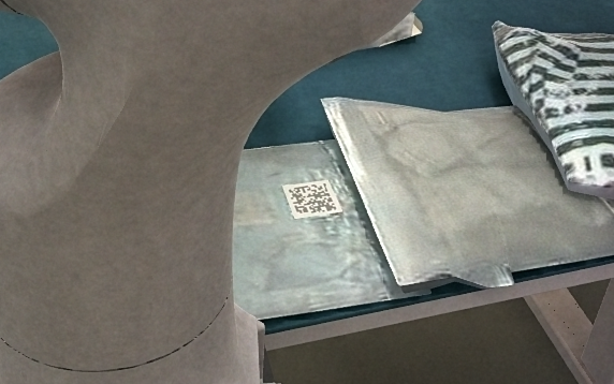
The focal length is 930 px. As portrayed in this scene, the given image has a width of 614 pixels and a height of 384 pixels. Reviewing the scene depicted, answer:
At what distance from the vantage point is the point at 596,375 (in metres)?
1.456

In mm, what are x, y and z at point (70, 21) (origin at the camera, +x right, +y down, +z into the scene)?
(-68, -49, 266)

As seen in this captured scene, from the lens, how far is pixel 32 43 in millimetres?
843

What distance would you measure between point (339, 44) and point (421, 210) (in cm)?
39.9

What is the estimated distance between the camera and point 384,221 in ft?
2.128

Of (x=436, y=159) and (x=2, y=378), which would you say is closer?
(x=2, y=378)

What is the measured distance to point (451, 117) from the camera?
752 mm

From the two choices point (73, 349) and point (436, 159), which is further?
point (436, 159)

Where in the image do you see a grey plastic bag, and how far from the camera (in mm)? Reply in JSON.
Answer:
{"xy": [415, 189], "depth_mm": 672}

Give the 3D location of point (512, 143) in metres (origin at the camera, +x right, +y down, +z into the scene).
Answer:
(0.160, -0.038, 0.724)

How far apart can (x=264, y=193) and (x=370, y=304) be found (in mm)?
120

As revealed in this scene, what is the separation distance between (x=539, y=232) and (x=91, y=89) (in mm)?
446

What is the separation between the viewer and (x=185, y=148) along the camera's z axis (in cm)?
29.9

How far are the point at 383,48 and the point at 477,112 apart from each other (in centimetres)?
13.4

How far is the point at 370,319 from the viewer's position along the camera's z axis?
628mm

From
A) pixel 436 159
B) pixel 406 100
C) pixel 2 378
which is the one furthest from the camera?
pixel 406 100

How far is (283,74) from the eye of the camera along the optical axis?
0.920ft

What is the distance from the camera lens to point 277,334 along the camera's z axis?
609 millimetres
